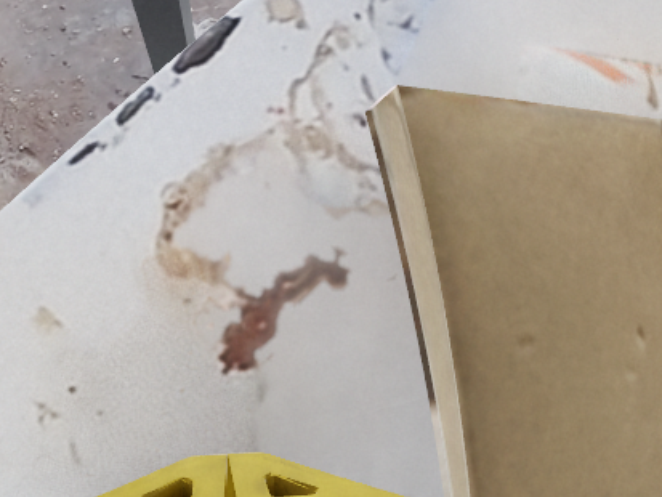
1. Determine the distance from pixel [651, 260] to pixel [633, 377]. Answer in centimeters. Number only.
2.9
2. What depth would a depth sensor at the camera report for pixel [627, 247], in centimeters? Number only.
16.7
3. distance from camera to pixel [460, 249], in centimeters? Number only.
14.6
4. Please compute the straight-line distance between pixel [627, 247] and pixel [496, 162]. Answer in centimeters. Number only.
4.2
5. i need the depth for pixel [489, 116]
Answer in centimeters. Number only.
15.8
6. Camera distance of pixel [496, 162], in centimeters? Number only.
15.6
7. distance pixel [489, 116] and pixel [460, 249]
Answer in centimeters. Number only.
3.2
8. ok so pixel [457, 340] and pixel [633, 377], which one is further away from the camera in this shot
pixel [633, 377]
